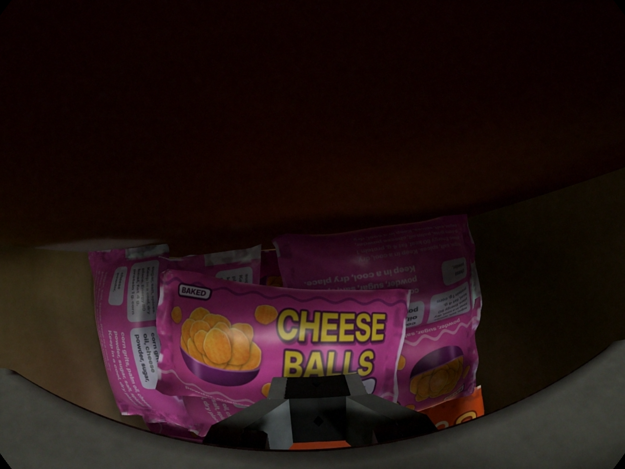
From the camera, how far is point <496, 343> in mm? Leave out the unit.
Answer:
146
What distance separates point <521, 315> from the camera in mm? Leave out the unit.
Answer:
123
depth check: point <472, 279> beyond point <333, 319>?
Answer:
yes
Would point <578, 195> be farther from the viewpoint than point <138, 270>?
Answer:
no
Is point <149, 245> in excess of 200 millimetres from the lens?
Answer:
no
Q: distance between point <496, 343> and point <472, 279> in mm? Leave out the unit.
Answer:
56
